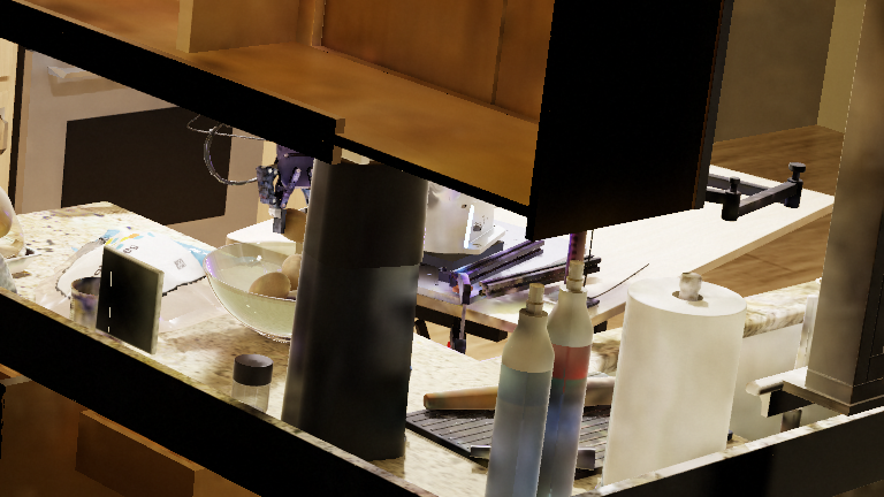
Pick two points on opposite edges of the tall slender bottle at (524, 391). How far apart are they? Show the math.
Real size ≈ 6.2 cm
Opposite edges: (498, 388), (548, 394)
Apparent size = sqrt((548 - 498)^2 + (394 - 388)^2) = 50 px
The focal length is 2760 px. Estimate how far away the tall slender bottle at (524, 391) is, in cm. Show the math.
Depth = focal length * real size / apparent size = 2760 * 6.2 / 50 = 342.2 cm
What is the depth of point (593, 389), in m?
4.026
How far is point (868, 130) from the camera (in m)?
3.528
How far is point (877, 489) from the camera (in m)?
4.201
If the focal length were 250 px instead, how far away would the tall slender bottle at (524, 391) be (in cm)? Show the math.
Depth = focal length * real size / apparent size = 250 * 6.2 / 50 = 31.0 cm
